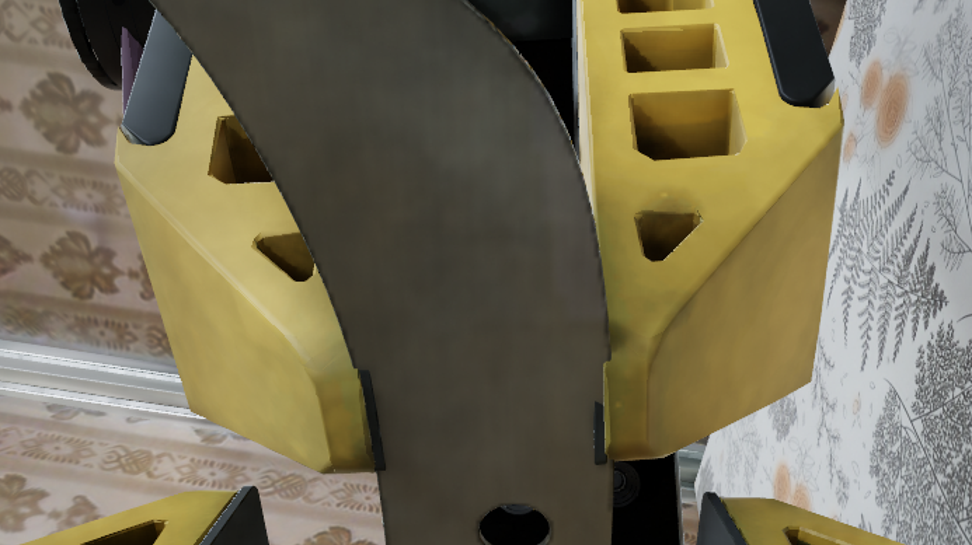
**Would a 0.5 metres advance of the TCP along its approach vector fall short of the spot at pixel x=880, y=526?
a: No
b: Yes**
a

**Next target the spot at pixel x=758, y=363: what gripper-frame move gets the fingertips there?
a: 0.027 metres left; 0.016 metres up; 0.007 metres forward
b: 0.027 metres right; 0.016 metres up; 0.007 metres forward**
b

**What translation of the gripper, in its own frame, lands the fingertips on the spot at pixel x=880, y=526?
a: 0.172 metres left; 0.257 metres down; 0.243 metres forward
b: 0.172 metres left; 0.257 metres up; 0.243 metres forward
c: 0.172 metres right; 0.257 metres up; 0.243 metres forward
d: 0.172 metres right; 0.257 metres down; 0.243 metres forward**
d

